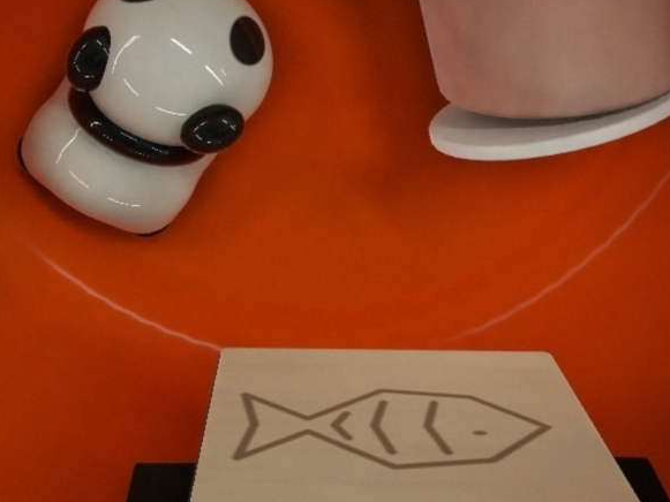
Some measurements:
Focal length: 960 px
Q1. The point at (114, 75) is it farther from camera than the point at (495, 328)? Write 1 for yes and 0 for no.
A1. 0

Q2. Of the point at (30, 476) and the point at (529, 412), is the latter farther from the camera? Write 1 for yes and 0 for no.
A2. 0

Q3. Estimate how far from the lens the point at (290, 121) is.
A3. 0.136 meters

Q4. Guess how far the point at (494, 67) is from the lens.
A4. 0.107 meters

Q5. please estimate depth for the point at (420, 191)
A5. 0.141 meters

